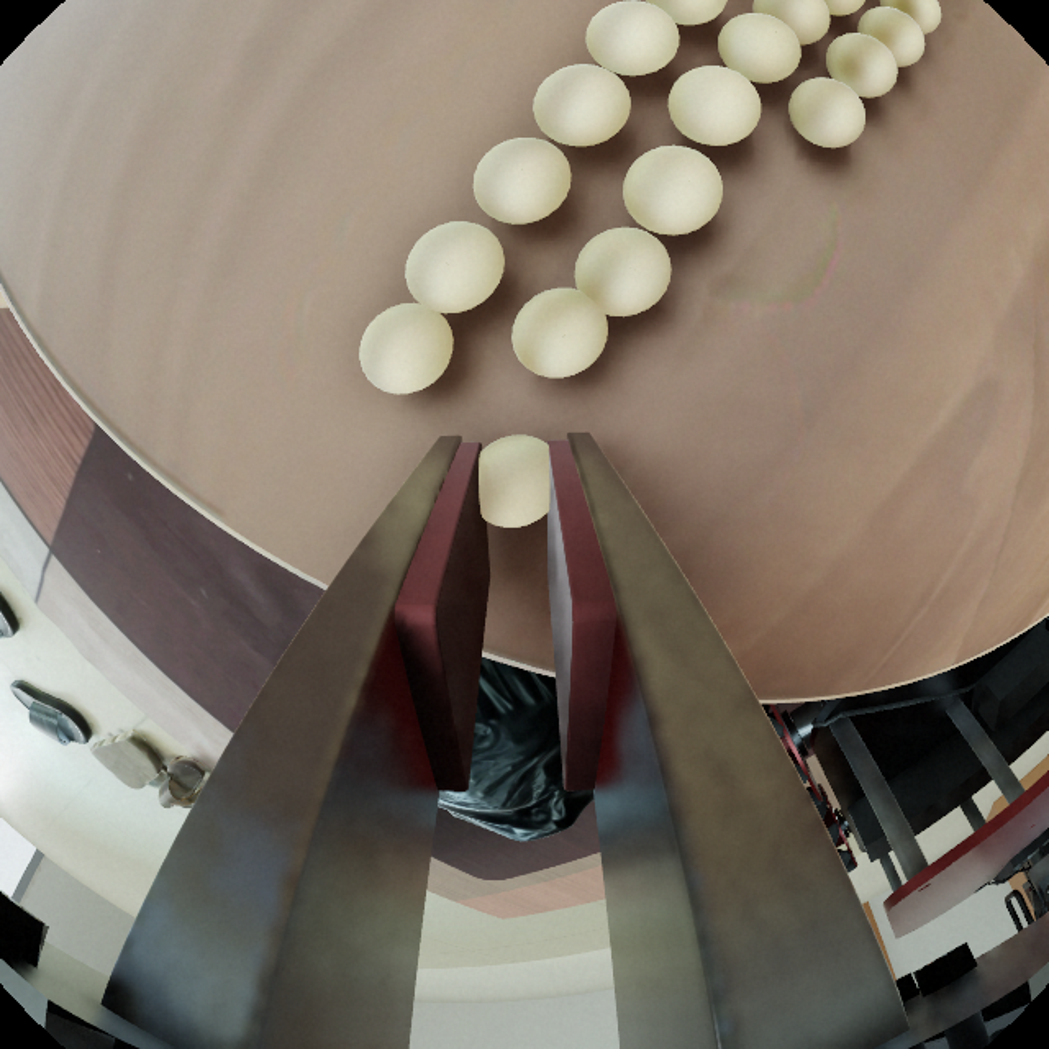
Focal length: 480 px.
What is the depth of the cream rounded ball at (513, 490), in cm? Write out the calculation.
Real span: about 1.2 cm
Endpoints: (513, 435), (513, 527)
Span in the image = 527 - 435 = 92 px
Distance = focal length * real span / span in the image = 480 * 1.2 / 92 = 6.3 cm
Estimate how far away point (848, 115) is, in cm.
4.2
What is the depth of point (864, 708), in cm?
33.8
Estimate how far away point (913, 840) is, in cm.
21.5
